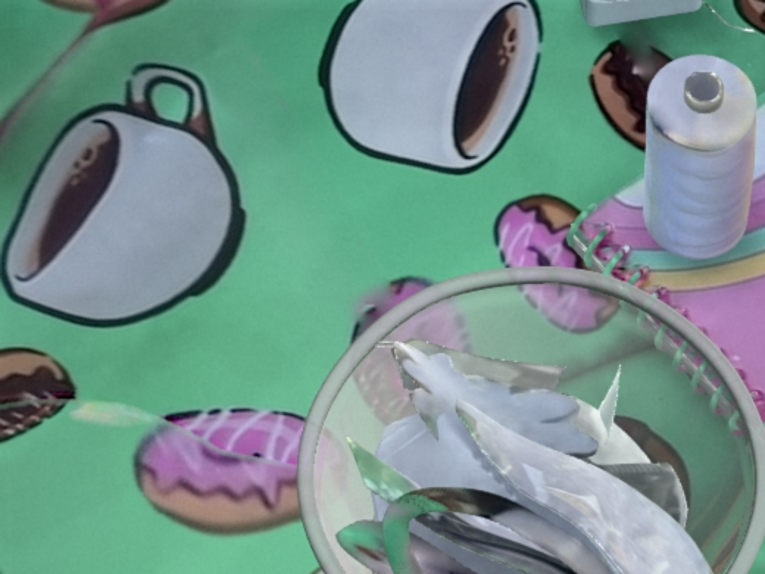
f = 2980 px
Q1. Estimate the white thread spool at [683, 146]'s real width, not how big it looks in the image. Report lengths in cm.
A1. ~2.9 cm

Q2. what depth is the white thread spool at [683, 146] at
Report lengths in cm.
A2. ~78.3 cm

